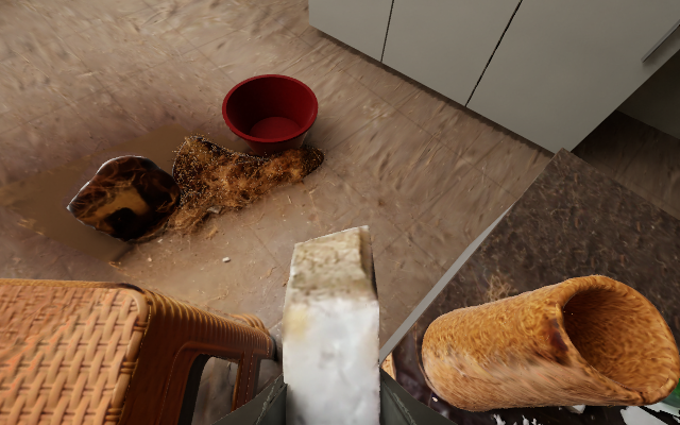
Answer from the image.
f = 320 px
What's the range from the camera to the brown hollow cylinder at [503, 340], in centimetres? Roughly is fine. Leave out the unit. 25
Depth reading at the surface at [184, 340], in centimetres? Roughly is fine. Leave out the unit. 38
Let me know whether the long block at [338, 312] is farther from the camera than 5.2 cm. yes
How far is the red basin at [270, 102] from where the picture was taken, in centimetres? Roughly is fine. Leave out the unit. 117
Tell me the distance between the camera and the surface at [349, 9]. In centimetres, please. Roughly is fine. Leave out the unit. 127
Depth estimate for the surface at [488, 329], please. In centimetres, please. Roughly is fine. Leave out the unit. 28
Where along the depth axis is the surface at [442, 409], counting from the camera, in centimetres? Roughly is fine. Leave out the unit. 39
How far away does the surface at [530, 307] sit from the point where this was shot, in centimetres? Roughly is fine. Leave out the unit. 23
